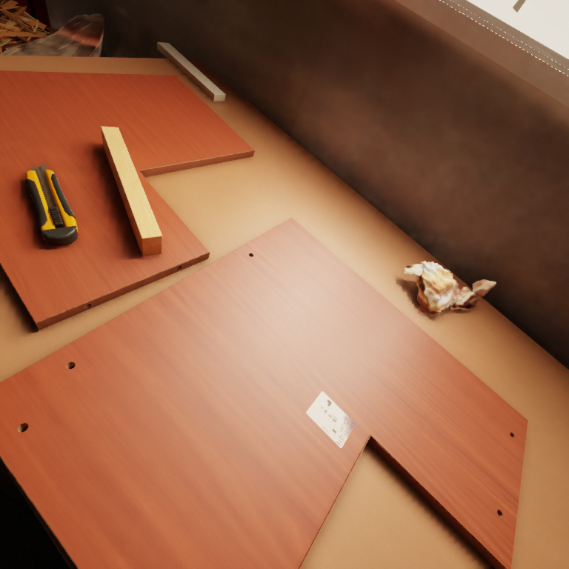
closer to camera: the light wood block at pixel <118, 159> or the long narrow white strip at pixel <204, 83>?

the light wood block

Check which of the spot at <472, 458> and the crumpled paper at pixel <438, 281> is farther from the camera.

the crumpled paper at pixel <438, 281>

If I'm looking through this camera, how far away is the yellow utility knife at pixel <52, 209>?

approximately 15.8 in

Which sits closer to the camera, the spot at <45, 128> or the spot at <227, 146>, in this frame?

the spot at <45, 128>

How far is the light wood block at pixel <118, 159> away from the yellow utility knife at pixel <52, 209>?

approximately 5.1 in

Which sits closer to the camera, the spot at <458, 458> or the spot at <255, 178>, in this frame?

the spot at <458, 458>

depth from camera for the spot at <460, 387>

approximately 19.3 in

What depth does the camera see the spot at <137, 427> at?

approximately 12.2 in

